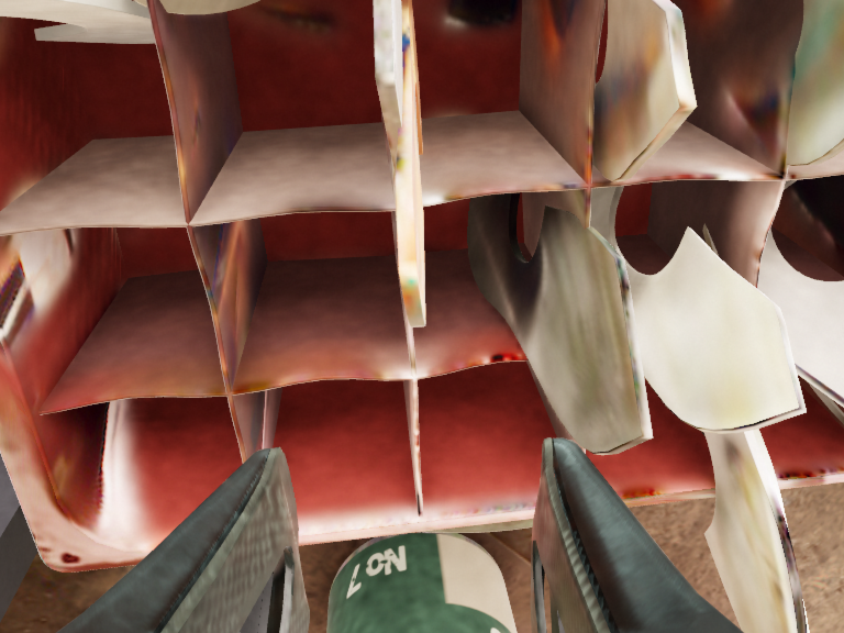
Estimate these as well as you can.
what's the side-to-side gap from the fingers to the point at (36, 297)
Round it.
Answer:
From here, 0.12 m left.
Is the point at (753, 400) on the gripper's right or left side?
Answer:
Right, as far as I can tell.
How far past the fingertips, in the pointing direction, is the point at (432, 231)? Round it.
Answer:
Roughly 0.22 m.
